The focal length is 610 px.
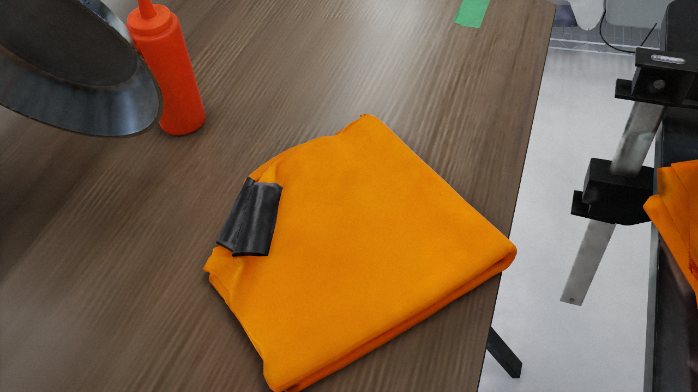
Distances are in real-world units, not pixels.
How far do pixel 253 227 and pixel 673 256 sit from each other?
22.3cm

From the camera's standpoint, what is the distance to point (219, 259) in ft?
1.155

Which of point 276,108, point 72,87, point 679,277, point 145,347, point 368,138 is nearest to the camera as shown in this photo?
point 679,277

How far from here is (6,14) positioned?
320mm

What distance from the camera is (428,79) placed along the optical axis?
47.8cm

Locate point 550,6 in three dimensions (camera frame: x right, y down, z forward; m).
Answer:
(0.177, -0.167, 0.538)

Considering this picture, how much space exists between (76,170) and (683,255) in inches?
15.07

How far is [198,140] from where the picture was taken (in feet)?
1.461

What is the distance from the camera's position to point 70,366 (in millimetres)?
327

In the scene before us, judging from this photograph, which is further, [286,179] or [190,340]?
[286,179]

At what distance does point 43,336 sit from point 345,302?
170 millimetres

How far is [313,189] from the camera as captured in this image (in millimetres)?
375

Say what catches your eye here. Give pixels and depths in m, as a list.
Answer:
- orange cloth [311, 305]: 0.324 m
- bar clamp [619, 181]: 0.414 m

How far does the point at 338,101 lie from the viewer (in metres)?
0.466

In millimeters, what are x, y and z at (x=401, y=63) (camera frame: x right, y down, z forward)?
(42, -107, 494)

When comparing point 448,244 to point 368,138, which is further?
point 368,138

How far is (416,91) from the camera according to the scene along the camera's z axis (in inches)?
18.44

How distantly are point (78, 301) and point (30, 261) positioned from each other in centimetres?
5.0
